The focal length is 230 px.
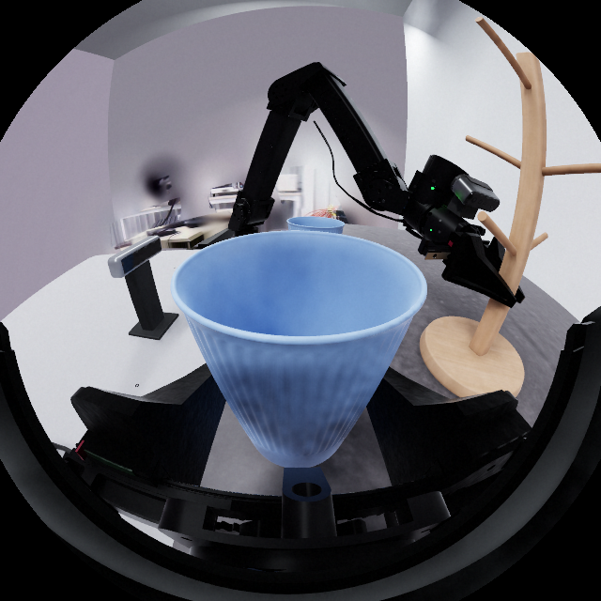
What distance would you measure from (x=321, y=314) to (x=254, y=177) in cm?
39.5

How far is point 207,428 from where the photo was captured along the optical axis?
86 millimetres

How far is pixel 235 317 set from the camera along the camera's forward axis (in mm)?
112

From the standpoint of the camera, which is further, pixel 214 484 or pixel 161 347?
pixel 161 347

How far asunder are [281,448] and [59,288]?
0.709 metres

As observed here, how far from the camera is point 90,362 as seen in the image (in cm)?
21.0

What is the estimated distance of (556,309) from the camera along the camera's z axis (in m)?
0.340

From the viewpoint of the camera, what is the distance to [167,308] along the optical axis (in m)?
0.330

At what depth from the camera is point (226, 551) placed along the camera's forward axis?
22 mm

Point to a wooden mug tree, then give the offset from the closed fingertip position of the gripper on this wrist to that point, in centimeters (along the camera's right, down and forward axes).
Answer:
(516, 253), offset (21.3, -8.0, 2.9)

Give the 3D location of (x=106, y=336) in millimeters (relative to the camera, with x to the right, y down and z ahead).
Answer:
(-284, 53, 257)

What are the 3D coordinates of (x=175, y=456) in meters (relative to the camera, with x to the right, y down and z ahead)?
(-0.043, 0.054, 0.060)

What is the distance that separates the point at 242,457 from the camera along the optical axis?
14.5cm

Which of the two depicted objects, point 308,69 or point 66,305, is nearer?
point 308,69

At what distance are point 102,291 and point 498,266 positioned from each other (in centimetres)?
67.6

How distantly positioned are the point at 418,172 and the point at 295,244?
25.9 cm

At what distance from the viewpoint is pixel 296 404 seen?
0.059 metres

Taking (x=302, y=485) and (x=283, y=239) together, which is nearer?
(x=302, y=485)
